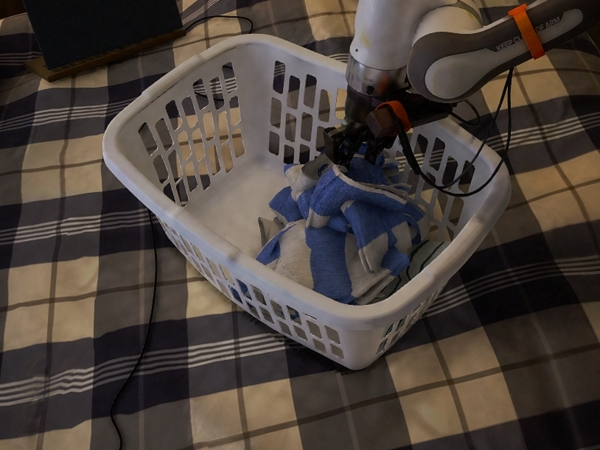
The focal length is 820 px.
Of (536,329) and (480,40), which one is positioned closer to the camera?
(480,40)

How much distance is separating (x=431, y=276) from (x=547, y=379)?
0.900 feet

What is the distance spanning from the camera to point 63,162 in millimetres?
1612

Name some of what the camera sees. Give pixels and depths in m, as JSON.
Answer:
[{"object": "white laundry basket", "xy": [212, 218], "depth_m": 1.514}]

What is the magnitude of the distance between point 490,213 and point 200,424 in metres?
0.53

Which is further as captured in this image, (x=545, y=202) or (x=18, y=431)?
(x=545, y=202)

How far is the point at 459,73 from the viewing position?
41.40 inches

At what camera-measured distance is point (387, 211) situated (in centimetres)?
130.0

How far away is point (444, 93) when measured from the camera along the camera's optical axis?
1.07 metres

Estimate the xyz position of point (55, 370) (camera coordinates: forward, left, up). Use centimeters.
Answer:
(132.4, 39.3, -23.4)

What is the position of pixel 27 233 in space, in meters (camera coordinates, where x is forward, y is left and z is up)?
(1.500, 0.497, -0.015)

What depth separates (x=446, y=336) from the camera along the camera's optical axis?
1.29 m

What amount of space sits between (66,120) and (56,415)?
0.67m

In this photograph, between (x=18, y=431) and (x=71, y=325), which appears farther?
(x=71, y=325)

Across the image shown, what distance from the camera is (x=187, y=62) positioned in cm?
140.1

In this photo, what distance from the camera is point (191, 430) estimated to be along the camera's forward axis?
123.3 cm

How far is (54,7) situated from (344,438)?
1093 mm

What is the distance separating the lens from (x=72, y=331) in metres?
1.37
